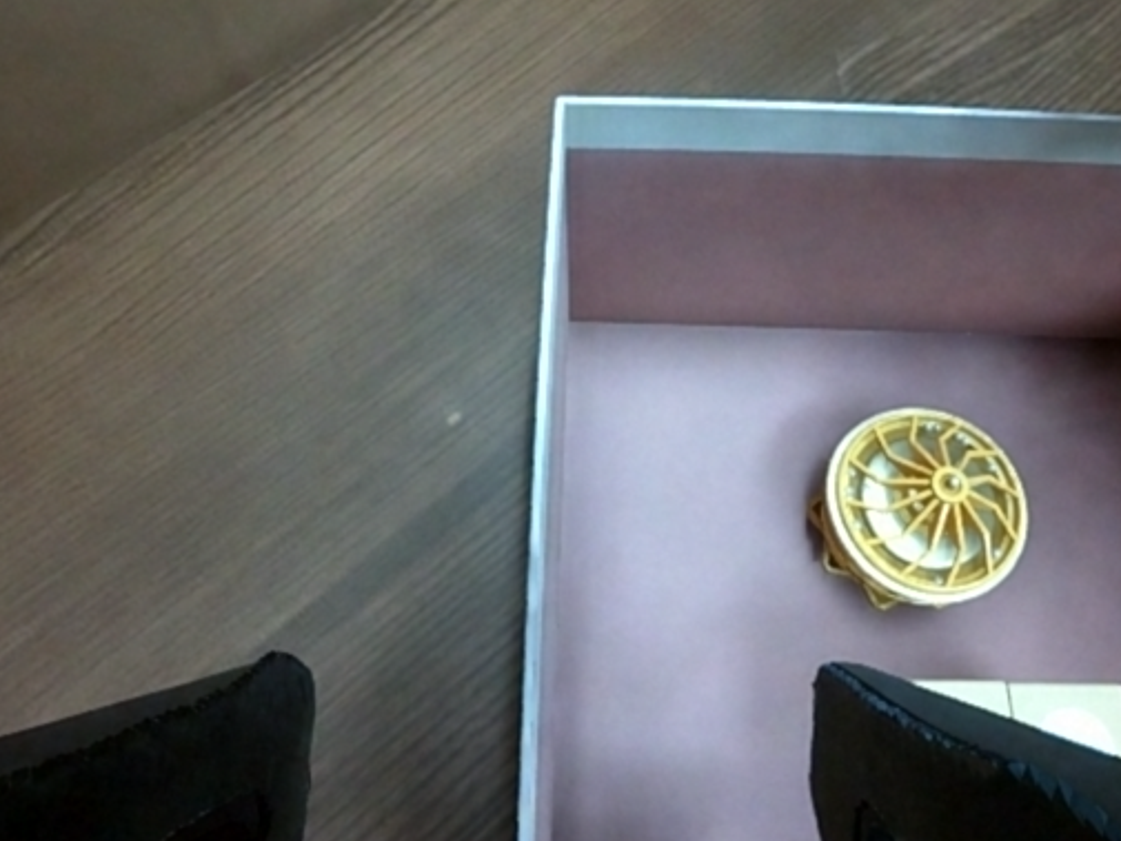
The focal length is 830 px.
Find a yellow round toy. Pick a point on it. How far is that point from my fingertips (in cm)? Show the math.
Where the fingertips would meet: at (566, 728), depth ≈ 8.0 cm
Yellow round toy: at (902, 469), depth ≈ 20.9 cm
Forward = object depth - fingertip depth = 20.9 - 8.0 = 12.9 cm
Right of the fingertips ≈ 7.8 cm
Down from the fingertips ≈ -2.2 cm
Distance = √(forward² + right² + down²) = √(12.9² + 7.8² + (-2.2)²) = 15.2 cm
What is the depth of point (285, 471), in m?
0.23
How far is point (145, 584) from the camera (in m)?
0.22
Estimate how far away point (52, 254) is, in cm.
25.5
